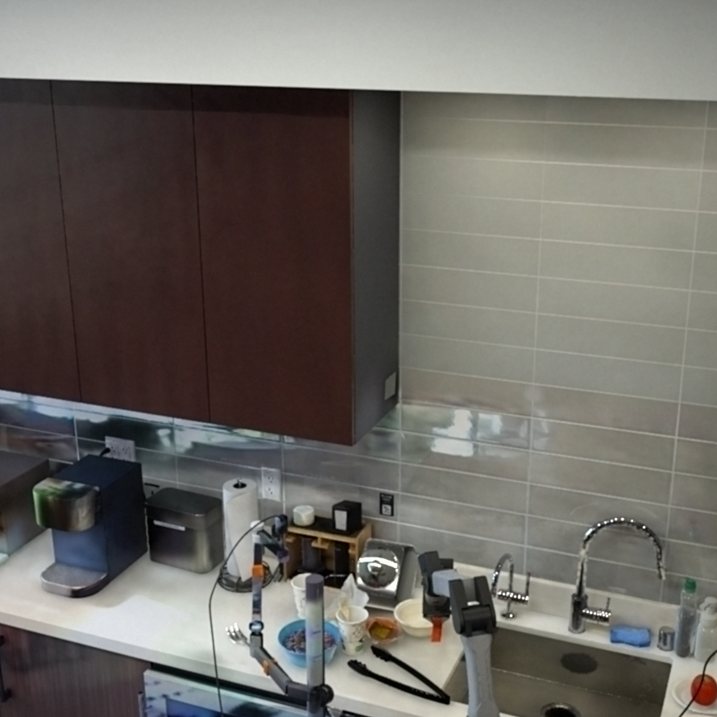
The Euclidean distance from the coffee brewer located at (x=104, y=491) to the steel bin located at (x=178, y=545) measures thirty-one centimetres.
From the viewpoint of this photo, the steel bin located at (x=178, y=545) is three hundred forty-one centimetres away.
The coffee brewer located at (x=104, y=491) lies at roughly three hundred twenty-seven centimetres from the camera.
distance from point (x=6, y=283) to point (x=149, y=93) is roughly seventy-eight centimetres
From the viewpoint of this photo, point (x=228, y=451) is three hundred forty-seven centimetres away.
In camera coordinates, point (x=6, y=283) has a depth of three hundred fifteen centimetres.
